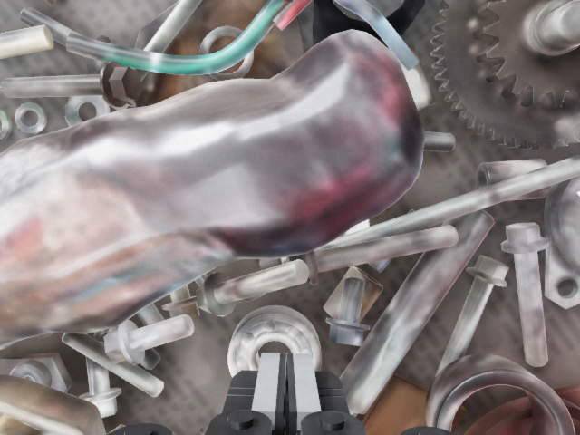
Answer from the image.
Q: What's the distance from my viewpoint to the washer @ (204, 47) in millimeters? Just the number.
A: 159
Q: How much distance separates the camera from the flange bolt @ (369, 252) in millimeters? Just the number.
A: 149
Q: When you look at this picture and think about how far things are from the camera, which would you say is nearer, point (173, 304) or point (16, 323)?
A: point (16, 323)
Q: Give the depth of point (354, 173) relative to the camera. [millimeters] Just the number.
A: 122
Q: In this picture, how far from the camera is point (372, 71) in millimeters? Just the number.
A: 123
